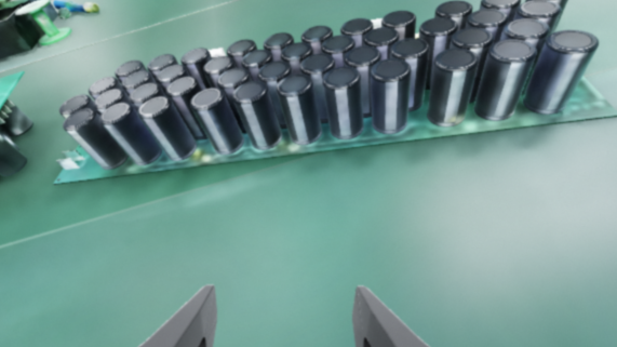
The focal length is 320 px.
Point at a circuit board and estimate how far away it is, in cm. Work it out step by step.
Pixel: (458, 84)
Opposite edges: (59, 113), (597, 48)
Apparent span = √((597 − 59)² + (113 − 48)²) = 542 px
Physical span ≈ 50.7 cm
Distance from the camera = focal length × physical span / apparent span = 320 × 50.7 / 542 = 29.9 cm
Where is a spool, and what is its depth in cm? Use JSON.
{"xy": [40, 18], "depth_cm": 68.3}
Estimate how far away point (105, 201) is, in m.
0.351
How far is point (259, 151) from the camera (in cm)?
34.8
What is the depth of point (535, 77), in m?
0.290
